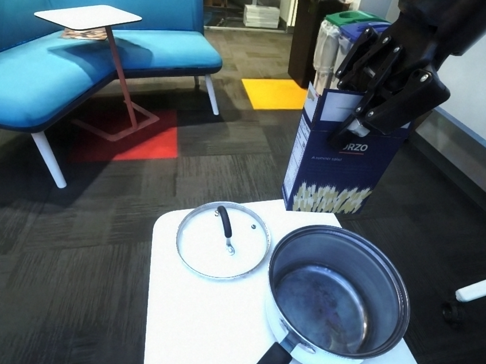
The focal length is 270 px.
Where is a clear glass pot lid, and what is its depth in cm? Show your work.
Position in the image: (204, 232)
Edges: (175, 240), (270, 240)
Size in the image = 270 − 175 = 95 px
Actual size ≈ 16.5 cm
Distance = focal length × actual size / size in the image = 270 × 16.5 / 95 = 46.9 cm
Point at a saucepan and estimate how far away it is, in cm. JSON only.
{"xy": [330, 285], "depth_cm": 43.9}
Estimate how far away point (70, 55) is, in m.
1.46
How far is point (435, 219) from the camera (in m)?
1.48
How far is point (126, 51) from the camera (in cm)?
160.6
